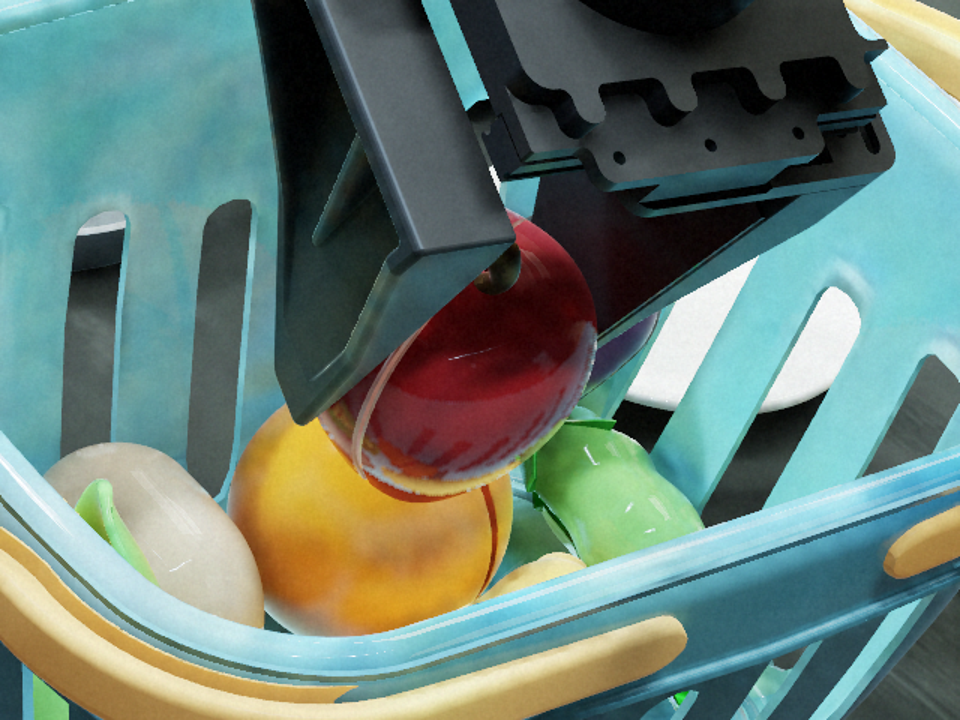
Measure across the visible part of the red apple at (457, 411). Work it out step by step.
Actual size: about 5.4 cm
Opposite edges: (382, 492), (584, 277)
Size in pixels = sqrt((584 - 382)^2 + (492 - 277)^2) = 295 px
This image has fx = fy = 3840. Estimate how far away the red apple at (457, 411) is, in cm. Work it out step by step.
Depth = focal length * actual size / size in pixels = 3840 * 5.4 / 295 = 70.3 cm
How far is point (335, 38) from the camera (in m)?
0.623
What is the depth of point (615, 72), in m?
0.619
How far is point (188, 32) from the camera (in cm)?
74.7
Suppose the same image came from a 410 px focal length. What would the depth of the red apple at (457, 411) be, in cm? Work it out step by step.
Depth = focal length * actual size / size in pixels = 410 * 5.4 / 295 = 7.5 cm
